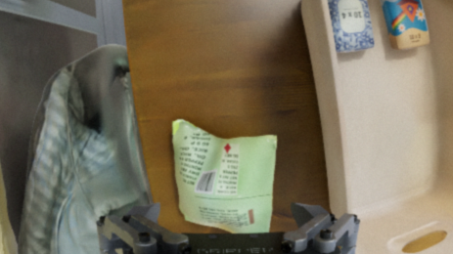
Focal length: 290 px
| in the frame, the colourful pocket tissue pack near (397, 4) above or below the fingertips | above |
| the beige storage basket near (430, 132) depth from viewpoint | 12 inches |
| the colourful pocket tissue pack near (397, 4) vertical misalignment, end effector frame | 7 inches up |
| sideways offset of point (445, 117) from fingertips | 11 inches right |
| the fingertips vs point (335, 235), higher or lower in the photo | higher |
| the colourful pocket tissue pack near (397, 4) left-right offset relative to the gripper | 7 inches right |
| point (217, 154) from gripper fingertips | 2 inches |
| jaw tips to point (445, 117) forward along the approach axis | 2 inches |
